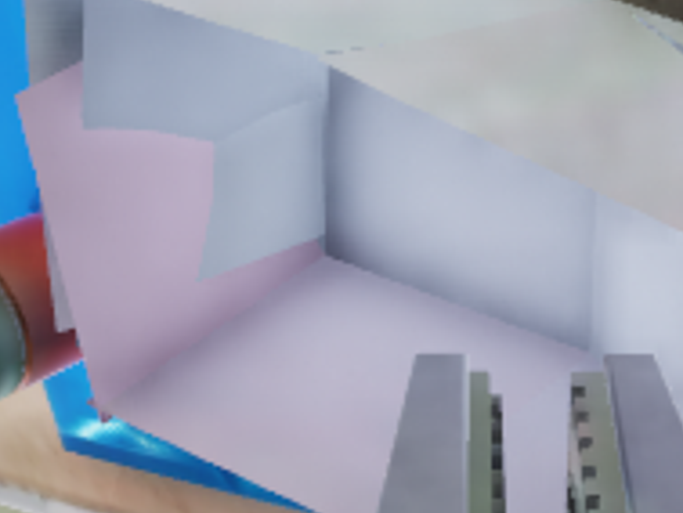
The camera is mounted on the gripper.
Q: Depth to the surface at 464,45, please. Tell me briefly.
A: 14.9 centimetres, roughly.
Q: How far apart are the surface at 117,471 and the surface at 56,27 in real space, point to point? Tell me briefly.
A: They're about 15.6 centimetres apart.
Q: Give me the depth of the surface at 117,471. Tell me briefly.
A: Its depth is about 31.1 centimetres.
Q: 31 centimetres — is the surface at 384,59 closer than that to the camera? Write 1 for yes and 0 for no.
A: 1
Q: Kindly provide the distance between the surface at 464,45 and the surface at 464,305. Tell me briefly.
A: I get 6.3 centimetres.
Q: dist the surface at 189,243 to the surface at 551,189? Tell me briefly.
A: The distance is about 4.9 centimetres.
Q: Depth estimate for the surface at 551,189, please. Tell me briefly.
A: Depth: 18.6 centimetres.
